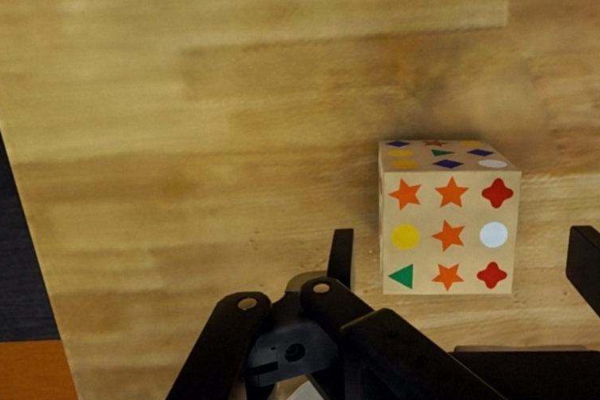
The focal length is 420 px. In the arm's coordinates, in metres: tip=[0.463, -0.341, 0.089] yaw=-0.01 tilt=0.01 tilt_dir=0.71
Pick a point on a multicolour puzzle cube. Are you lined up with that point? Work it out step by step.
Multicolour puzzle cube: at (447, 243)
Spot straight below the gripper: (450, 229)
Gap right in the picture: about -0.001 m
Gap up in the picture: about -0.007 m
Picture right, in the arm's axes = (cos(yaw), sin(yaw)) = (cos(-0.01), sin(-0.01)) = (1.000, -0.010)
Picture up, in the arm's axes = (-sin(yaw), cos(yaw)) = (0.010, 1.000)
Move = gap right * picture right + gap up * picture up = -0.001 * (1.000, -0.010) + (-0.007) * (0.010, 1.000) = (-0.001, -0.007) m
Goal = tip + move = (0.463, -0.341) + (-0.001, -0.007) = (0.462, -0.348) m
Distance to move = sqrt((-0.001)^2 + (-0.007)^2) = 0.007 m
Lined up (within 0.02 m)? 0.007 < 0.02, so yes
